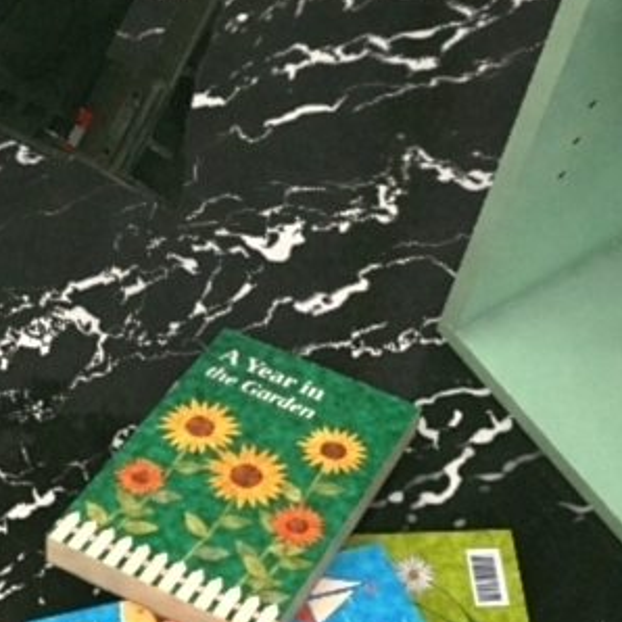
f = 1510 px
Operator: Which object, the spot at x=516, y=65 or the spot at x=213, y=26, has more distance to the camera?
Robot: the spot at x=516, y=65
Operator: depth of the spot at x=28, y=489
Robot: approx. 85.6 centimeters
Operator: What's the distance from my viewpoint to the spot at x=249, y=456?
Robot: approx. 83.1 centimeters
